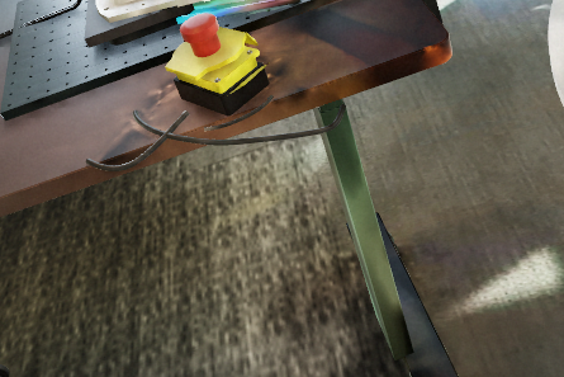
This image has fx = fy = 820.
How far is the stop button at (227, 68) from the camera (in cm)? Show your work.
Actual size ≈ 10.4 cm
Edges: (176, 48), (268, 84)
Size in pixels = √((268 − 176)² + (84 − 48)²) = 99 px
Distance = focal length × actual size ÷ size in pixels = 820 × 10.4 ÷ 99 = 86.1 cm
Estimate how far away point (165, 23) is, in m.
0.996
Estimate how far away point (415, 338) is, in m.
1.438
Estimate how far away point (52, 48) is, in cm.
106.9
